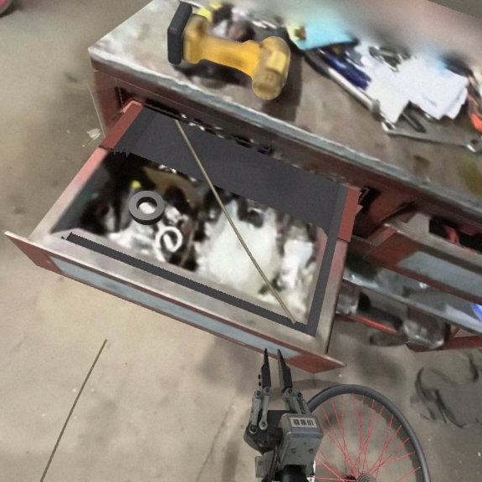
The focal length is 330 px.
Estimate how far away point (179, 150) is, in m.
0.635
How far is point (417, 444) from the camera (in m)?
1.158
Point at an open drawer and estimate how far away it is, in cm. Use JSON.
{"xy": [197, 249], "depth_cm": 55.0}
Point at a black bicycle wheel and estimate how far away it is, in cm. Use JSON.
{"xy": [318, 399], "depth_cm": 106.7}
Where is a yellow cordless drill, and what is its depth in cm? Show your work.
Pixel: (262, 65)
Opposite edges: (168, 27), (287, 74)
Size in the image = sqrt((287 - 168)^2 + (74 - 27)^2) = 128 px
True size: about 19.2 cm
Distance from the camera = focal length * true size / size in the image = 330 * 19.2 / 128 = 49.5 cm
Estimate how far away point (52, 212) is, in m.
0.475
